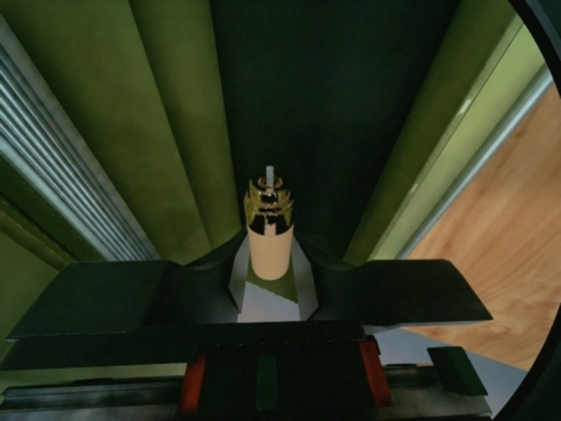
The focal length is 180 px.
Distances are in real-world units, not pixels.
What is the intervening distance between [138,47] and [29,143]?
0.054 meters

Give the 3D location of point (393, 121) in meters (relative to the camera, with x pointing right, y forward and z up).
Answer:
(0.064, 0.100, 0.051)

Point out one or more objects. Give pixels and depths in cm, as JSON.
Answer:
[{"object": "beige bottle", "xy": [272, 266], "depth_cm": 14.3}]

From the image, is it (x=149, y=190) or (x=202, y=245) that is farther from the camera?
(x=202, y=245)

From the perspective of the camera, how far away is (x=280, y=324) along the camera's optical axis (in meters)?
0.030

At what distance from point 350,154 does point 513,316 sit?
0.233m

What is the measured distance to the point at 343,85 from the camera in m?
0.100

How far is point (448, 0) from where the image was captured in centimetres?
7.1

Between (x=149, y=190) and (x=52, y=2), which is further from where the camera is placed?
(x=149, y=190)

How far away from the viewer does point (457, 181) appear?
63mm

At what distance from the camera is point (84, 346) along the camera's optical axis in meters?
0.027

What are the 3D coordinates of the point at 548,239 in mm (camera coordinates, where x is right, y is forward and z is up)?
(190, 124, -21)

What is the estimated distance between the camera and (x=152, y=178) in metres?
0.086

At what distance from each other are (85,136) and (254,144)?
0.099 m

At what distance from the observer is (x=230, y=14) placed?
0.329 ft

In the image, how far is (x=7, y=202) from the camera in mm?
49

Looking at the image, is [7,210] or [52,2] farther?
[7,210]

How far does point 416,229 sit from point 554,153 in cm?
10.4
